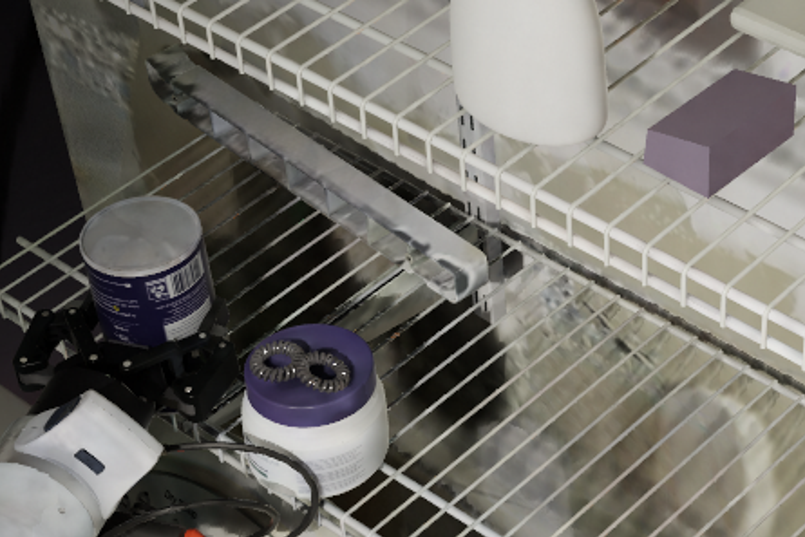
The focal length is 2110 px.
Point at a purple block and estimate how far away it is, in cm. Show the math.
Pixel: (690, 147)
Endpoints: (662, 174), (790, 83)
Span in pixels = √((790 - 662)² + (174 - 83)²) = 157 px
Real span ≈ 8.3 cm
Depth = focal length · real span / span in pixels = 2110 · 8.3 / 157 = 111.5 cm
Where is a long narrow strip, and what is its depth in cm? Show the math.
Pixel: (223, 105)
Endpoints: (299, 196), (330, 152)
Span in pixels = √((330 - 299)² + (196 - 152)²) = 54 px
Real span ≈ 4.6 cm
Depth = focal length · real span / span in pixels = 2110 · 4.6 / 54 = 179.7 cm
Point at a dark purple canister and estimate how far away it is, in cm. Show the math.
Pixel: (149, 255)
Endpoints: (90, 286), (208, 255)
Span in pixels = √((208 - 90)² + (286 - 255)²) = 122 px
Real span ≈ 8.4 cm
Depth = focal length · real span / span in pixels = 2110 · 8.4 / 122 = 145.3 cm
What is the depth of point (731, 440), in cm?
167.3
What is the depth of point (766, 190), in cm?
147.7
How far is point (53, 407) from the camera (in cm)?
140.1
